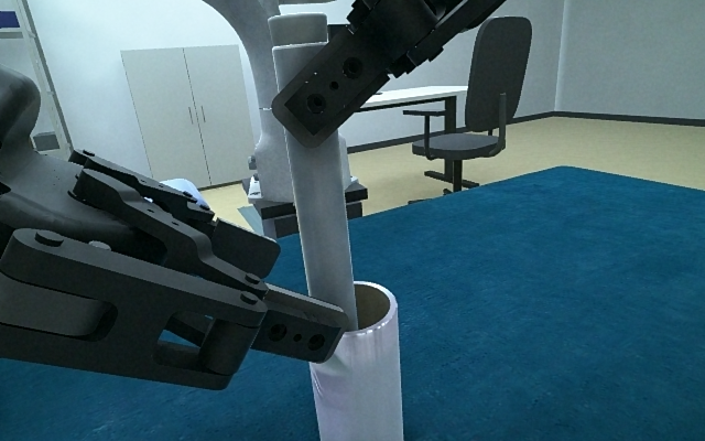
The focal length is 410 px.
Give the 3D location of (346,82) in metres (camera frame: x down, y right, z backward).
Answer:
(-0.044, -0.002, -0.129)

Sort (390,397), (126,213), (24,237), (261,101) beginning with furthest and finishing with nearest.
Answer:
(261,101)
(390,397)
(126,213)
(24,237)

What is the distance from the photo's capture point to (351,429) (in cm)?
19.4

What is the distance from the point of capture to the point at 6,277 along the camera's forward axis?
81mm

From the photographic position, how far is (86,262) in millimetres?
86

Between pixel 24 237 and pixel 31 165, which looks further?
pixel 31 165

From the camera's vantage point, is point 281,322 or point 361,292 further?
point 361,292

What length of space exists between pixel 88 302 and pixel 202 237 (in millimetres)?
46

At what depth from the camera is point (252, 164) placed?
0.69m

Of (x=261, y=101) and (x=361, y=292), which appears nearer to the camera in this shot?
(x=361, y=292)

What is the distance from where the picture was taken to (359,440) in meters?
0.20

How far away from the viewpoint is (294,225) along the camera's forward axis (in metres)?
0.61

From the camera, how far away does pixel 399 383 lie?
20.3 cm

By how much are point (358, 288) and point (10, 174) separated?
14.8cm

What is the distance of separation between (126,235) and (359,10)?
0.317 feet

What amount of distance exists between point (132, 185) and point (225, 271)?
6.4 centimetres

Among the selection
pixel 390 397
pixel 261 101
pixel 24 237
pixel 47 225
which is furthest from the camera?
pixel 261 101

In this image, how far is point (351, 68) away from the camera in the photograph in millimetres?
134

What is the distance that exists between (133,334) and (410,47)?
99mm

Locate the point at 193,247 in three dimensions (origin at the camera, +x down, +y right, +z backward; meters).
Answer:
(0.008, -0.049, -0.125)

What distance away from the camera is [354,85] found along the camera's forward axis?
12.9 centimetres

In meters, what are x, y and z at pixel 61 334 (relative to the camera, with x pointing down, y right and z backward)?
(0.025, -0.063, -0.088)

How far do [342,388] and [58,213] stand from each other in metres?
0.13
